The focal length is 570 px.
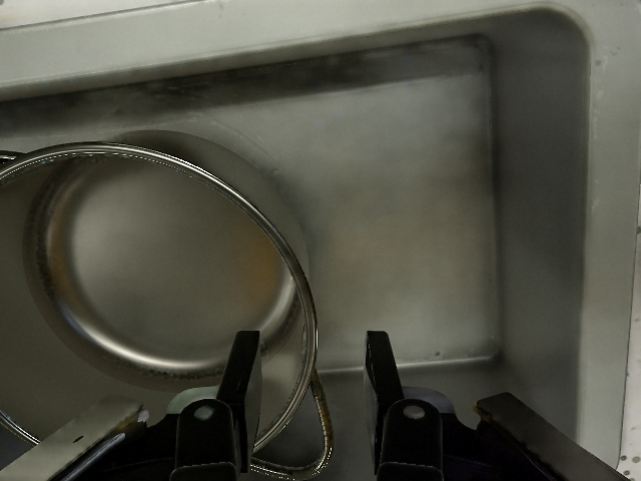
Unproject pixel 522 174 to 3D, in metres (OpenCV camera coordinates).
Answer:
(0.071, -0.023, 0.200)

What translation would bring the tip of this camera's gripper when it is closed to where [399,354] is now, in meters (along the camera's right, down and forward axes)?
(0.038, 0.018, 0.090)

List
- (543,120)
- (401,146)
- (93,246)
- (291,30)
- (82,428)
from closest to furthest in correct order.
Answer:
(82,428)
(291,30)
(543,120)
(401,146)
(93,246)

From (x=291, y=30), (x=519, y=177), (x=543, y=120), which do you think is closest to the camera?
(x=291, y=30)

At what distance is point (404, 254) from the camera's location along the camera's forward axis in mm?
242

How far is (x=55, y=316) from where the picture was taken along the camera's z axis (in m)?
0.251

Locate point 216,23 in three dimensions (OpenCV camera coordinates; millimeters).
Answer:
(-27, -56, 146)

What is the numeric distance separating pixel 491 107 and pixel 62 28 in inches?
5.86

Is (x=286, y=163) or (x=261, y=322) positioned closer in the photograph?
(x=286, y=163)

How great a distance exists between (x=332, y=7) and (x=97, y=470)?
0.390ft

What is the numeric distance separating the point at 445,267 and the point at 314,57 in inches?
4.02

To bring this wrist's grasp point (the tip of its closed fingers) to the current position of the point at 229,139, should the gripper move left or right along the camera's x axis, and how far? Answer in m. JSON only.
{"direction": "left", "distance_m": 0.034}

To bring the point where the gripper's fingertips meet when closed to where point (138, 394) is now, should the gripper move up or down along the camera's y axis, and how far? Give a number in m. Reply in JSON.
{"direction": "down", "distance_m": 0.034}

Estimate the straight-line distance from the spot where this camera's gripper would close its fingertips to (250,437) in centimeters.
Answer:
3.6

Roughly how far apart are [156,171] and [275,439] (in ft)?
0.398

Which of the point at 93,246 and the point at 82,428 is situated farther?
the point at 93,246

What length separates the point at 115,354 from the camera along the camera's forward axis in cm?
26.3

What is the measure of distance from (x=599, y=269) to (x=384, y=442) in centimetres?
9.2

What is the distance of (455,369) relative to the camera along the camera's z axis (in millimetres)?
259

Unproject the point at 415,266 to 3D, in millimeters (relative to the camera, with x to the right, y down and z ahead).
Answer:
(41, 11, 244)

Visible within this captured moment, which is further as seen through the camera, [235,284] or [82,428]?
[235,284]

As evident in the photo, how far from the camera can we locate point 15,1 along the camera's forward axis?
148 millimetres

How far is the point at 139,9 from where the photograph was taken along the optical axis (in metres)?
0.146

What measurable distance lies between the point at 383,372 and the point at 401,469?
0.043 meters

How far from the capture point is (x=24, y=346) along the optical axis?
22.9cm

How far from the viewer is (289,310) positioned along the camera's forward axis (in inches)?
9.87

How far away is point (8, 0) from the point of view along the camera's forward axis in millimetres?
148
